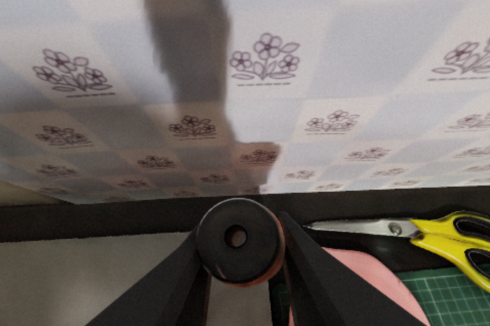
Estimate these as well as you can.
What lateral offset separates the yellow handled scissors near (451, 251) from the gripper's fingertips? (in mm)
right by 215 millimeters

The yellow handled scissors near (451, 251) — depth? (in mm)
203 millimeters

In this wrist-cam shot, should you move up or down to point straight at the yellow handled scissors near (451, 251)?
down

